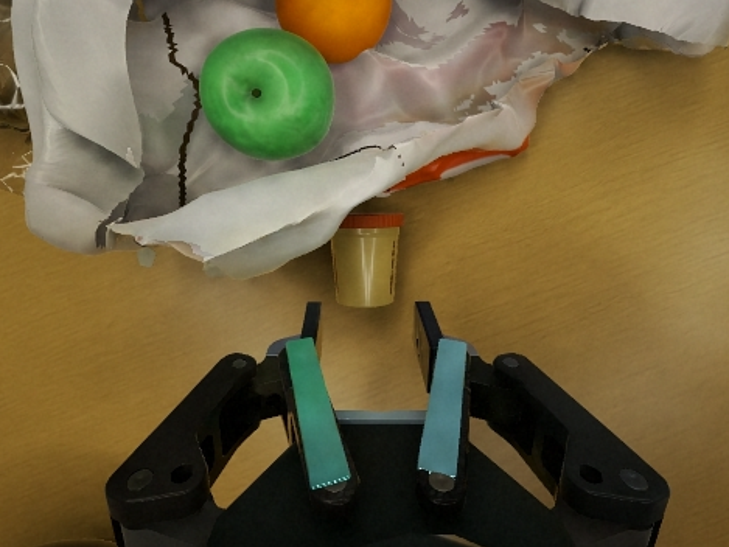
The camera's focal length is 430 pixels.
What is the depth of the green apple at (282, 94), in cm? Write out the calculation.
Actual span ≈ 7.6 cm
Edge pixels: (198, 94), (334, 94)
Span in pixels = 334 - 198 = 136 px
Depth = focal length · actual span / span in pixels = 430 · 7.6 / 136 = 24.0 cm
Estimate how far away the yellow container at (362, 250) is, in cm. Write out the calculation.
Actual span ≈ 4.7 cm
Edge pixels: (365, 228), (365, 307)
Span in pixels = 307 - 228 = 79 px
Depth = focal length · actual span / span in pixels = 430 · 4.7 / 79 = 25.6 cm
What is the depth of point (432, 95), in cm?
27.9
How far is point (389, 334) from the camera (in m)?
0.29
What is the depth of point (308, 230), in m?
0.21
